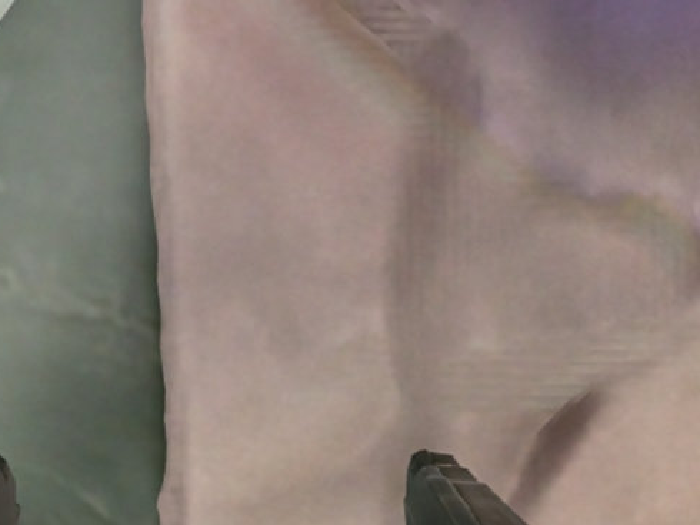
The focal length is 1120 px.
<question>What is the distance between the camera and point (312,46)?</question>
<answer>0.184 m</answer>
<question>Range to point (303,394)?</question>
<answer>0.197 m</answer>
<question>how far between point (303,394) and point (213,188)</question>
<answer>0.040 m</answer>
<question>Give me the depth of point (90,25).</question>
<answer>0.184 m</answer>
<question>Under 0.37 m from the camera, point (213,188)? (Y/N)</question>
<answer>Y</answer>
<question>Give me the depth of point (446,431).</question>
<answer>0.201 m</answer>
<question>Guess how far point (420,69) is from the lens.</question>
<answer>0.187 m</answer>
